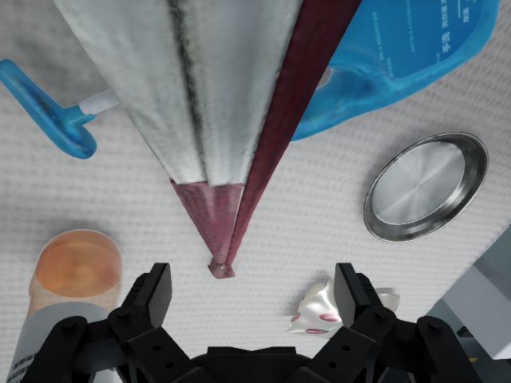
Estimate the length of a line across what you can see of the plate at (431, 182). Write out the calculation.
Actual size ~ 14.1 cm
Edges: (368, 230), (483, 143)
Apparent size = sqrt((483 - 368)**2 + (230 - 143)**2) = 144 px
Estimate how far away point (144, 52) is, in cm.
18.5
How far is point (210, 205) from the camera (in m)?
0.28
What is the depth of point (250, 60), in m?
0.19
